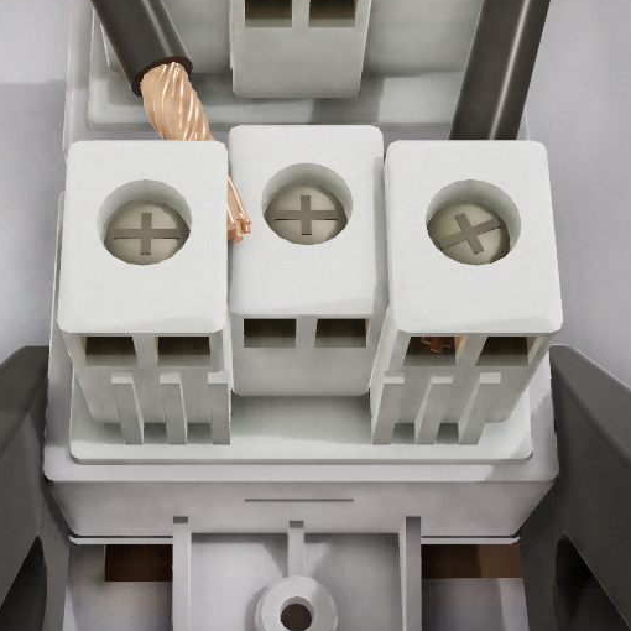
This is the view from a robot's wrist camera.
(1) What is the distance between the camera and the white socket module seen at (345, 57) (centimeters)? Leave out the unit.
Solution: 9.4
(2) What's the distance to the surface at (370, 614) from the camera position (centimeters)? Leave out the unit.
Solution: 10.0
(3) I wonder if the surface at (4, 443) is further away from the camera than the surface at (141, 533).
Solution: no
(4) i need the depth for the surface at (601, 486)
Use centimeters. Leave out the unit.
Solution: 8.2
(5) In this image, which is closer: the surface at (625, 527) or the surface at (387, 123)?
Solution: surface at (625, 527)
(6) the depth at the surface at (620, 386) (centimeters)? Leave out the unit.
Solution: 9.0
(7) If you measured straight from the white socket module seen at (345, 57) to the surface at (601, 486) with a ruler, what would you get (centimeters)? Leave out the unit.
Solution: 3.5
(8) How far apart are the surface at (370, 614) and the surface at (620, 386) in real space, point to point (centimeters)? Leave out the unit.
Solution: 2.6
